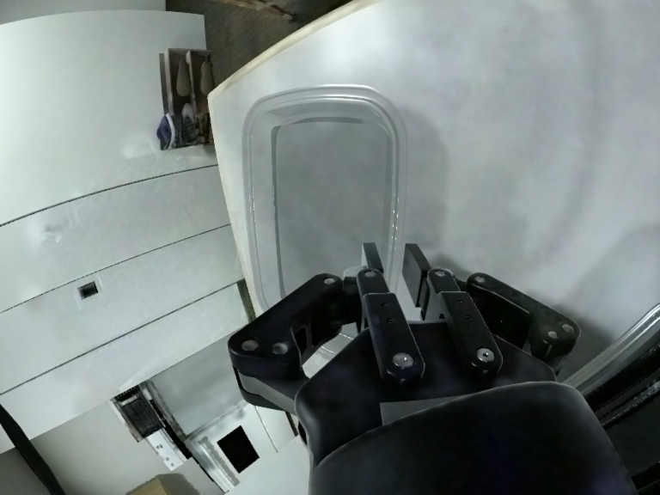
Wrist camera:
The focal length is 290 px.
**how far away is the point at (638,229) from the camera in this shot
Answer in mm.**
Around 88 mm.

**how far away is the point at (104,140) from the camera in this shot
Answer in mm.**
Around 1078 mm.

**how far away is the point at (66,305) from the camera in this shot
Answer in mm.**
Around 971 mm.

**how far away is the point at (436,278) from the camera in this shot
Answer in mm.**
Around 121 mm.

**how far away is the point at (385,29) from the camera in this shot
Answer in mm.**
Around 144 mm.

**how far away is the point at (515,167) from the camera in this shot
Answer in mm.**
Around 129 mm.

